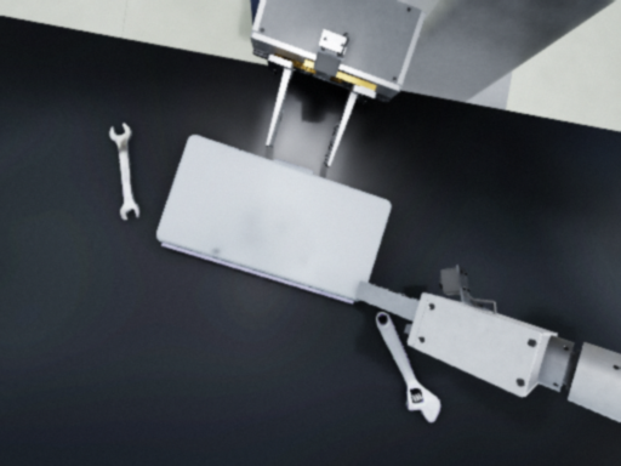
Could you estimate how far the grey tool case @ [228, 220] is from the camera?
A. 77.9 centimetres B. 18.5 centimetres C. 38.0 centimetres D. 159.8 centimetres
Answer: C
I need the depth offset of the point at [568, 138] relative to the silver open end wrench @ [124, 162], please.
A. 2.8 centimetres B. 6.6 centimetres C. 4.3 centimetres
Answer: B
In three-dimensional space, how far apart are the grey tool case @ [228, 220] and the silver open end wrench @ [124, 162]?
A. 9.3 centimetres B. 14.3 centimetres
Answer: B
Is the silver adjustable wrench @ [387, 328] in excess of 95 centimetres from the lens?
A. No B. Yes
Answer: A
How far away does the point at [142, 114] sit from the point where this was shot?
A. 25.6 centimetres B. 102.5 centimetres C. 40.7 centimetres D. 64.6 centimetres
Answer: C
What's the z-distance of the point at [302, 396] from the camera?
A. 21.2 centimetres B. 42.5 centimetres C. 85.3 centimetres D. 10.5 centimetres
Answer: B
